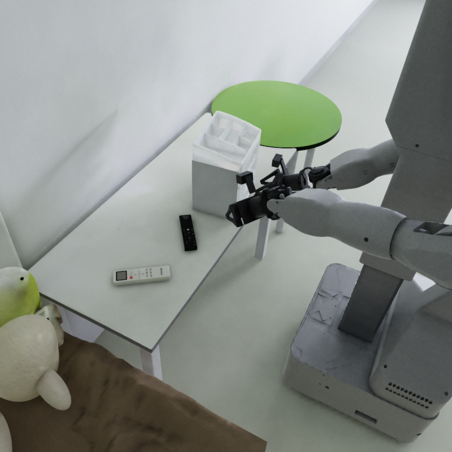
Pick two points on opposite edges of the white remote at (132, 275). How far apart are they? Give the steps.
Real size ~ 16.3 cm
Opposite edges: (113, 278), (169, 272)
Apparent size = sqrt((169 - 113)**2 + (278 - 272)**2) = 56 px
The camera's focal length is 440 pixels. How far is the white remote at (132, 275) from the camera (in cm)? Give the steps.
Depth = focal length * real size / apparent size = 440 * 16.3 / 56 = 128.1 cm
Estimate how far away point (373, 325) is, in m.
1.497
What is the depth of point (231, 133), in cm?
150.9
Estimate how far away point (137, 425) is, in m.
1.123
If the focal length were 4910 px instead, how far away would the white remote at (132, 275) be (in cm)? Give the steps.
Depth = focal length * real size / apparent size = 4910 * 16.3 / 56 = 1429.2 cm
